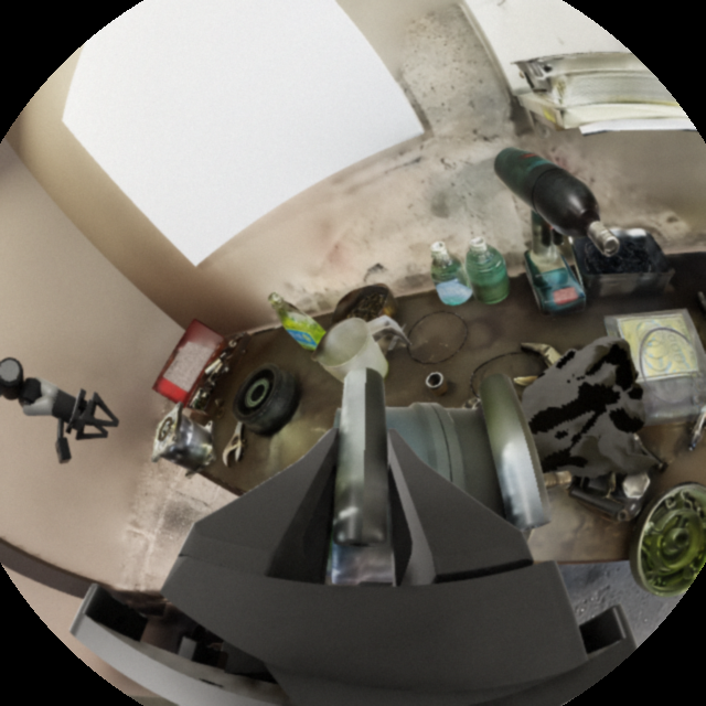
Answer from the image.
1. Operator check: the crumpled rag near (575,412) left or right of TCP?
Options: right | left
right
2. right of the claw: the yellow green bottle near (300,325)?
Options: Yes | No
No
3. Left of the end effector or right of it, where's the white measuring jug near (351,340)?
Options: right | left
left
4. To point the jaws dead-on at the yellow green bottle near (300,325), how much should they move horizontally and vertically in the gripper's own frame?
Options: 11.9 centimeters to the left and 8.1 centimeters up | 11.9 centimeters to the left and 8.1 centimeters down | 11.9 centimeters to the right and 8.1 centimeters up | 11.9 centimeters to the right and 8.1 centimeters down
11.9 centimeters to the left and 8.1 centimeters down
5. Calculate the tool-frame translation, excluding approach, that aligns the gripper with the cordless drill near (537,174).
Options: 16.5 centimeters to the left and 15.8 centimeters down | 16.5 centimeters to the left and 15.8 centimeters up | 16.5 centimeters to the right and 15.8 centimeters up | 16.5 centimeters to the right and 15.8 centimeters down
16.5 centimeters to the right and 15.8 centimeters up
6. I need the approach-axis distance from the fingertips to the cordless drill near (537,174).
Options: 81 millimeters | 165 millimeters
165 millimeters
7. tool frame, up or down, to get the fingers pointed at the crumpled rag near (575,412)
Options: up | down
down
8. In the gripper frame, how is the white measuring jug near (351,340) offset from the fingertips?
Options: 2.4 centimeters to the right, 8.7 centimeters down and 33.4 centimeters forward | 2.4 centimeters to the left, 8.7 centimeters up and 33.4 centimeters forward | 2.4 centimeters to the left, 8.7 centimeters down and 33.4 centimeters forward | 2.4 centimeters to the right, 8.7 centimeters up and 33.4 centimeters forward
2.4 centimeters to the left, 8.7 centimeters down and 33.4 centimeters forward
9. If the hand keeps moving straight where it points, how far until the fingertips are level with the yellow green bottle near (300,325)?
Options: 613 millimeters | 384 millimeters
384 millimeters
